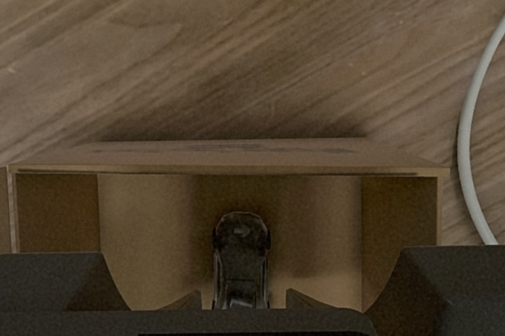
Please report the up or down distance, in the wrist camera image, between the gripper's pointing line and the black toy car at pixel column 249, row 245.
up: 0.020 metres

What's the distance between the gripper's fingertips and the white ethernet cable at pixel column 502, row 24?
0.188 metres

How much reach is still needed along the approach axis to get level with the black toy car at pixel column 249, row 245?
0.012 metres

Q: lateral offset of the black toy car at pixel column 249, row 245 from the end effector's fingertips.
right: 0.003 metres

